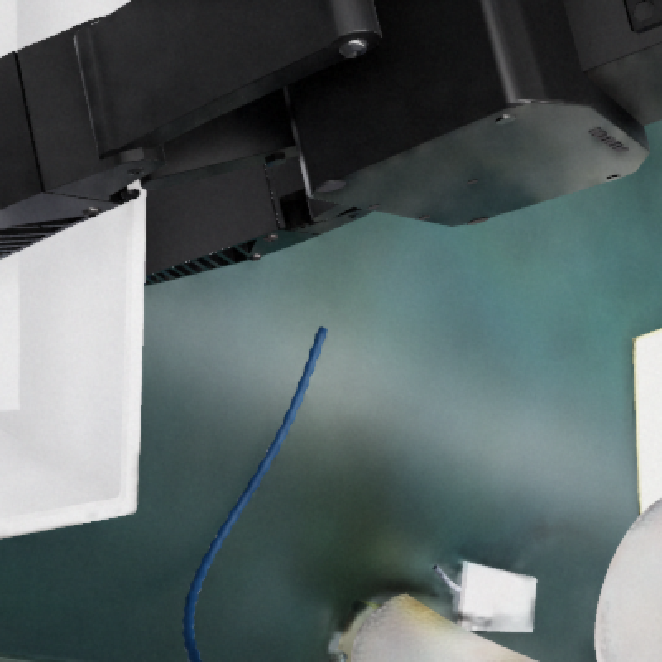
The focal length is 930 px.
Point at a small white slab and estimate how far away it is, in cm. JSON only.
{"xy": [487, 591], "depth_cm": 42.3}
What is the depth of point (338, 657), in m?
0.374
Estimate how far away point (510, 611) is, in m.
0.434
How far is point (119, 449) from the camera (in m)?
0.217
